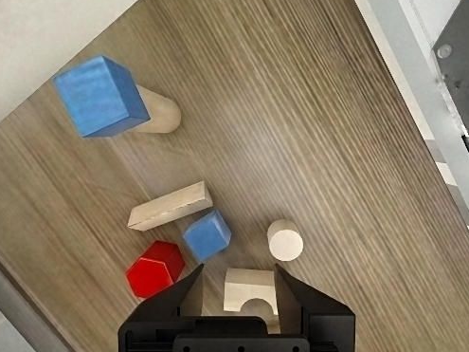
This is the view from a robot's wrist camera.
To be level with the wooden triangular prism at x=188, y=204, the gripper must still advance 4.5 centimetres.
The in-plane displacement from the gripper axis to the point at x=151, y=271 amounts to 7.5 centimetres left and 1.3 centimetres down.
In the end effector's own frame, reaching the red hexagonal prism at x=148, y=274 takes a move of 7.7 centimetres left, 1.5 centimetres down and 3.9 centimetres forward.
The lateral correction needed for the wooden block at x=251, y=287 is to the right.
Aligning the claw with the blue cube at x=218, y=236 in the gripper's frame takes 1.8 centimetres left and 1.7 centimetres up.
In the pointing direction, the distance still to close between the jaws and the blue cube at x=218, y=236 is 4.0 centimetres.
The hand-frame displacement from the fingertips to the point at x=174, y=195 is 5.9 centimetres left, 5.1 centimetres up and 6.2 centimetres forward.
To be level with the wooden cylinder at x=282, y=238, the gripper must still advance 3.8 centimetres.
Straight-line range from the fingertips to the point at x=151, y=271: 8.5 centimetres.
